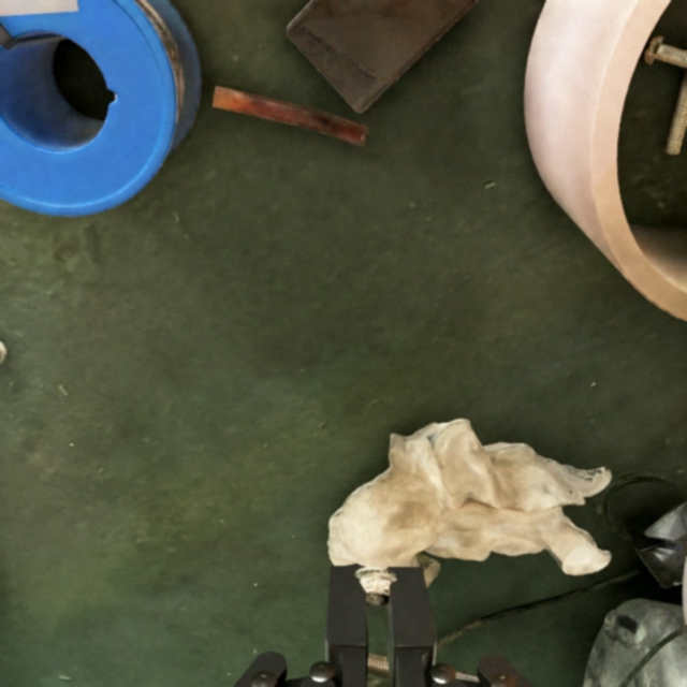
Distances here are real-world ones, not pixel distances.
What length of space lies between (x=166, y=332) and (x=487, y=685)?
12.9 centimetres

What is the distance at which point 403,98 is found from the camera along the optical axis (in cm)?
18.1

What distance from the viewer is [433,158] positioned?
7.41 inches

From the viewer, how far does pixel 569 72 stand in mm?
151

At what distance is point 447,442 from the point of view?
7.07 inches

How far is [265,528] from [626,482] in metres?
0.120

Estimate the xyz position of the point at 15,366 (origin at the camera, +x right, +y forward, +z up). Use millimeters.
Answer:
(-96, 208, -7)

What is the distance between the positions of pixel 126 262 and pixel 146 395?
0.042 meters

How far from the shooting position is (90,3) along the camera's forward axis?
13.2 centimetres

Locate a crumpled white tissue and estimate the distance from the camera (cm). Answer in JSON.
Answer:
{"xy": [454, 496], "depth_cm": 18.5}

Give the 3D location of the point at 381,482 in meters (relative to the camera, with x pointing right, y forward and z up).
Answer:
(0.012, 0.215, -0.042)

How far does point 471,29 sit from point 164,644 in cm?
22.8

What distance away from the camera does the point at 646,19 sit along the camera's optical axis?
13.1cm

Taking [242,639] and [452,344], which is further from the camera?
[242,639]

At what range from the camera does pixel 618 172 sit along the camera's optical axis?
193 millimetres

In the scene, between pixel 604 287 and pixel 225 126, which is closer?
pixel 225 126

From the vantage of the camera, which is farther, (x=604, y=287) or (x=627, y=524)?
(x=627, y=524)

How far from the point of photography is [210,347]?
20.9 cm

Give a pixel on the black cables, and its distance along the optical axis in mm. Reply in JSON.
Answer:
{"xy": [558, 599], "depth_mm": 260}
